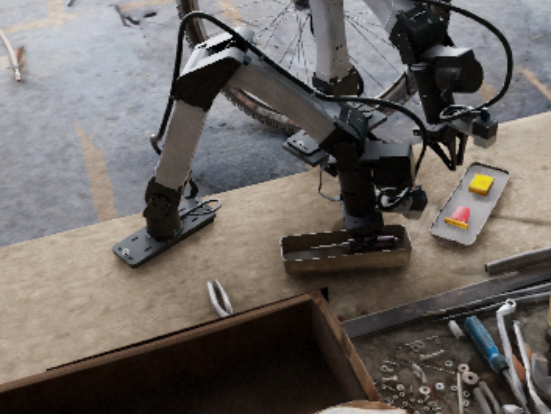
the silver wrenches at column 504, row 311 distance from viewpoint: 1.4 meters
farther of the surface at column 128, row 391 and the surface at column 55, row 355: the surface at column 55, row 355
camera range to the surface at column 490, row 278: 1.5 meters
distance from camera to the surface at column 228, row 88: 2.0 meters
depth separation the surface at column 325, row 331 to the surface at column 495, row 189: 0.5 meters
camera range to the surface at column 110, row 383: 1.2 meters
